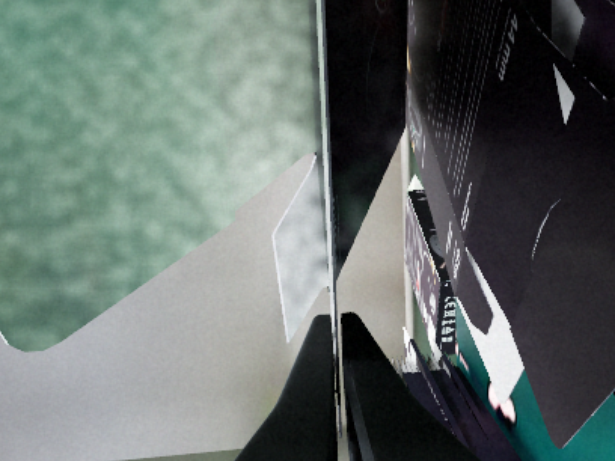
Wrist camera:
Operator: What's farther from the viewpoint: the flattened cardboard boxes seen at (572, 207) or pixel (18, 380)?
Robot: The farther one is pixel (18, 380).
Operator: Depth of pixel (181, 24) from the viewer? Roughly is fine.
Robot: It's roughly 7 cm from the lens.
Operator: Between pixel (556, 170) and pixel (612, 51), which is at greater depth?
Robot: Pixel (556, 170) lies farther out.
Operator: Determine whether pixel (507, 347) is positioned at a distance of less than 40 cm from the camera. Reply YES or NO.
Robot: YES
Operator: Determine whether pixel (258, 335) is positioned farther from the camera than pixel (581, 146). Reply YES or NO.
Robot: YES
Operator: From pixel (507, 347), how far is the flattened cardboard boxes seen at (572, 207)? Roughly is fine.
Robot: It's about 8 cm.
